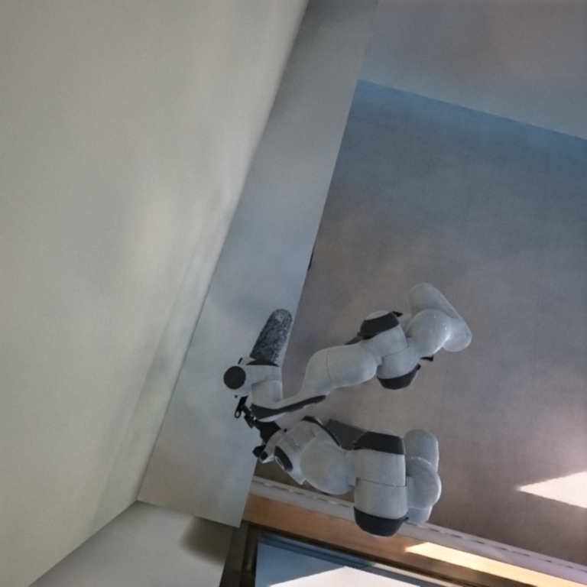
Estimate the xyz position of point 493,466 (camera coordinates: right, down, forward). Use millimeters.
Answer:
(1285, 1113, 2289)

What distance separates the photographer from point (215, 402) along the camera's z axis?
144.9 cm

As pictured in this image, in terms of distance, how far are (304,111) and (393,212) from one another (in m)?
1.17

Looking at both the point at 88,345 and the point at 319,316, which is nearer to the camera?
the point at 88,345

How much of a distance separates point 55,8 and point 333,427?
2072 mm

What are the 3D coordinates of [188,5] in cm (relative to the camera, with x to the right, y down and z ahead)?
(-22.0, -60.3, 74.6)

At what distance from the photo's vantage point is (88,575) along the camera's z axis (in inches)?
32.19

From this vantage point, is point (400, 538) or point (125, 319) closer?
point (125, 319)

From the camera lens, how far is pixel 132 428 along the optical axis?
108.7 centimetres

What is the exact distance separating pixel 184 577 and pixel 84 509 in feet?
1.01

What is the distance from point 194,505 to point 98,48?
142.3 cm

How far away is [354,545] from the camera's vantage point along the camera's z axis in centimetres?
175.1

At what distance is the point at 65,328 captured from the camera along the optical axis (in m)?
0.62

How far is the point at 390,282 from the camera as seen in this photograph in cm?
259.0

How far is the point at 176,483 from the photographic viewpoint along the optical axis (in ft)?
4.46

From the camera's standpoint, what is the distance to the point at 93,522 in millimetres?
981

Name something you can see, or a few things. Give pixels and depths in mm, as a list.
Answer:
- grey duster (277, 328): 1393 mm

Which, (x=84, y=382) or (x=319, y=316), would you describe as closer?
(x=84, y=382)
